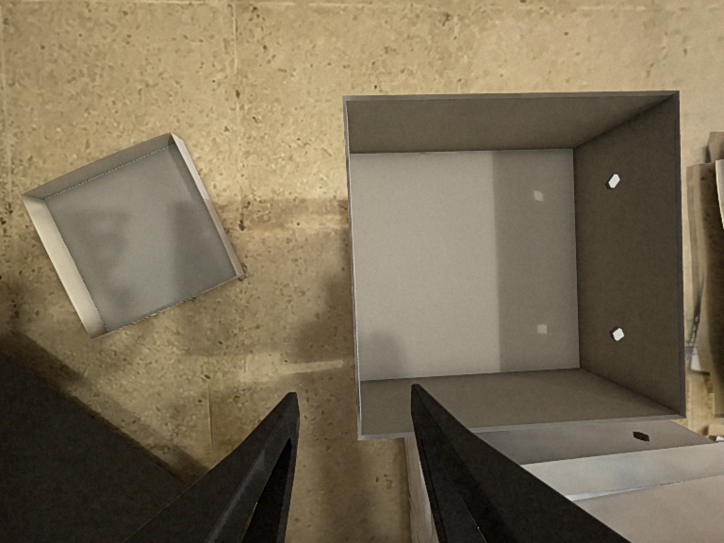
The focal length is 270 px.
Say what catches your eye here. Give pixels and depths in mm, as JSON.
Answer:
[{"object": "box lid", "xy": [181, 245], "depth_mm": 365}]

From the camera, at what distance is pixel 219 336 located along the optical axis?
371 millimetres

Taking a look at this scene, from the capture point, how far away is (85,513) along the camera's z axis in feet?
0.825

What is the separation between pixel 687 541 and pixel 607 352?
0.106 meters

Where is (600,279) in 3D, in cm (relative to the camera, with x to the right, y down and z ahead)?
(18.4, 0.6, 20.8)

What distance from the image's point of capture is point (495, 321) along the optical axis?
22.8cm

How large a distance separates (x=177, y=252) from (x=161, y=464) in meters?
0.296

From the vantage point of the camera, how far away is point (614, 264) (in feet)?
0.643

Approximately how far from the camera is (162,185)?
1.187 feet

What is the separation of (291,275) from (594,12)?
56.4cm

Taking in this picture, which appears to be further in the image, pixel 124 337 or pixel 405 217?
pixel 124 337

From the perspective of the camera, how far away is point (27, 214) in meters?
0.358

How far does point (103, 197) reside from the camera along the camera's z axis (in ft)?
1.179

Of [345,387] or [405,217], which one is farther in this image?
[345,387]

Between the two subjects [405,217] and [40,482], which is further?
[40,482]

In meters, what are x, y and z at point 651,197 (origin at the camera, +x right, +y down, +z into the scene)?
(0.183, -0.047, 0.170)

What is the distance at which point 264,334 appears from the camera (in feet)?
1.225

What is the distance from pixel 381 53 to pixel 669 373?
44.7 centimetres
